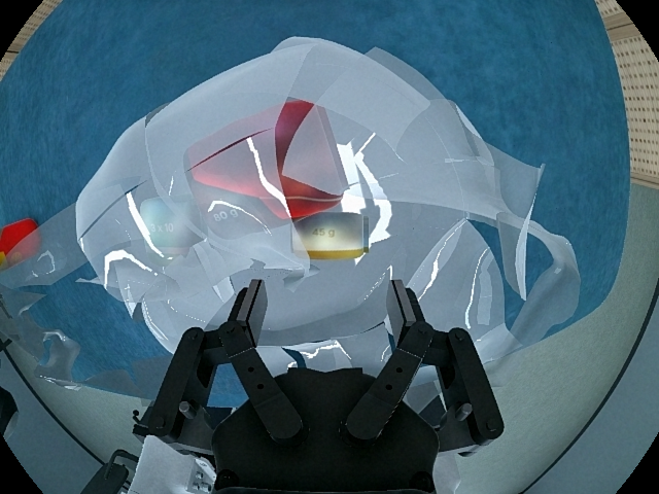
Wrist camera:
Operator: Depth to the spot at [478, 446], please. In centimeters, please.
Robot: I'd estimate 6.8cm.
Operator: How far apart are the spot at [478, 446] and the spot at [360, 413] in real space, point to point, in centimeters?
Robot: It comes to 5.2cm.
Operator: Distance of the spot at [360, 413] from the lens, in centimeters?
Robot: 7.4cm or so.
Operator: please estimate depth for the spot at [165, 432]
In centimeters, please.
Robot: Estimated at 6.5cm.
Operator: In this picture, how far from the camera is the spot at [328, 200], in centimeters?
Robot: It's 16.5cm away.
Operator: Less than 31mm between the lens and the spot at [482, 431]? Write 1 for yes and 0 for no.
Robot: 0
